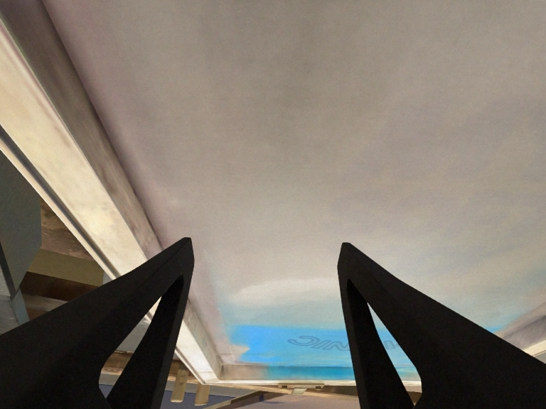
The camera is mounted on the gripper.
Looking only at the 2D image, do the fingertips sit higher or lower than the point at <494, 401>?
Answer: The fingertips are higher in the 2D image.
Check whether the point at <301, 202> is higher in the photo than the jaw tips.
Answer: Yes.
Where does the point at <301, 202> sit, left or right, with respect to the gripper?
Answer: Right, that's it.
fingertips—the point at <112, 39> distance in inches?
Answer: Around 4.2 in to the point at <112, 39>.
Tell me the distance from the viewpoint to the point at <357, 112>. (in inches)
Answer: About 5.4 in from the camera.
